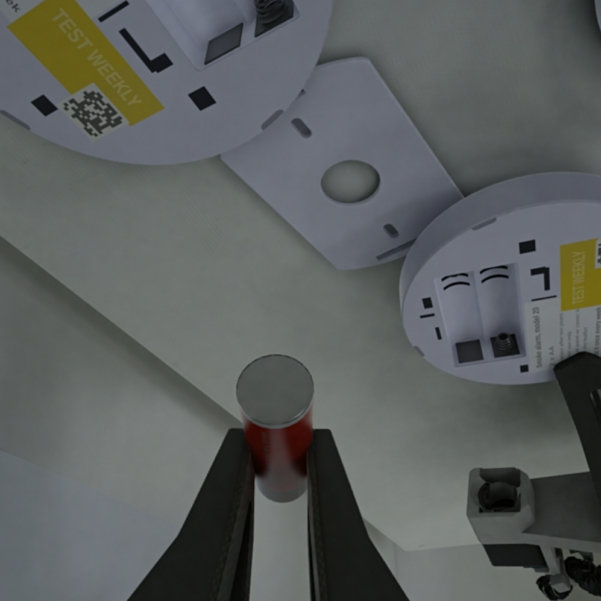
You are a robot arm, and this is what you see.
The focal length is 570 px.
What is the distance between the camera and the red battery seen at (283,404) in centimeters? Roughly is fine. Leave out the unit. 10
How far does the camera sit from the spot at pixel (147,205) in centimeters? Roughly is fine. Leave out the unit. 22
Report the depth value at the spot at pixel (451,44). Measure in centimeters. Roughly is fine. Leave out the unit. 17
